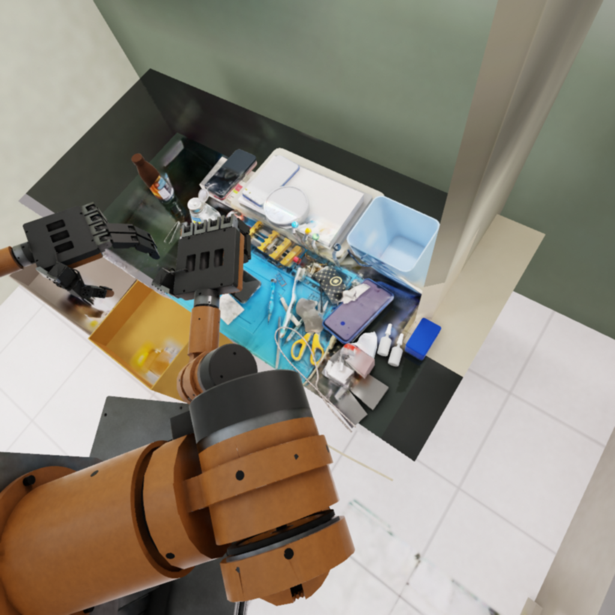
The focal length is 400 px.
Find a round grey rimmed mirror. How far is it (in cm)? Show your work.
Position in the image: (297, 205)
Edge pixels: (265, 216), (307, 197)
Apparent size = √((307 - 265)² + (216 - 197)²) = 46 px
Real size ≈ 11.0 cm
Depth = focal length × real size / apparent size = 400 × 11.0 / 46 = 95.7 cm
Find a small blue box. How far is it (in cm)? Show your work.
Position in the image: (423, 344)
Edge pixels: (412, 355), (432, 321)
Apparent size = √((432 - 412)² + (355 - 321)²) = 39 px
Real size ≈ 8.6 cm
Depth = focal length × real size / apparent size = 400 × 8.6 / 39 = 88.2 cm
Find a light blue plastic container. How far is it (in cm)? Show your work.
Position in the image: (400, 252)
Edge pixels: (380, 273), (412, 208)
Apparent size = √((412 - 380)² + (273 - 208)²) = 72 px
Real size ≈ 16.6 cm
Depth = focal length × real size / apparent size = 400 × 16.6 / 72 = 92.2 cm
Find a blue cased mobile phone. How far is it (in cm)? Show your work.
Position in the image: (341, 321)
Edge pixels: (333, 335), (381, 286)
Apparent size = √((381 - 333)² + (335 - 286)²) = 69 px
Real size ≈ 16.2 cm
Depth = focal length × real size / apparent size = 400 × 16.2 / 69 = 93.9 cm
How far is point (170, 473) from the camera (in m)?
0.371
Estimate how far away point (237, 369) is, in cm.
58.5
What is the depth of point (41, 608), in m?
0.376
